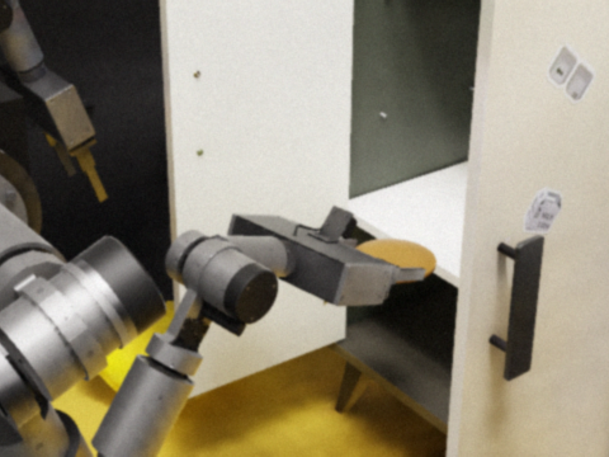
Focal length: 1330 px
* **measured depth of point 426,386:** 1.66 meters
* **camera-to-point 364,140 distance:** 1.66 meters
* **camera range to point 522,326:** 1.11 meters
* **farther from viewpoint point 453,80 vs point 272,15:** point 453,80
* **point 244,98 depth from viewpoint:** 1.49 meters
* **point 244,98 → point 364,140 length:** 0.22 meters
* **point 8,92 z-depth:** 1.15 meters
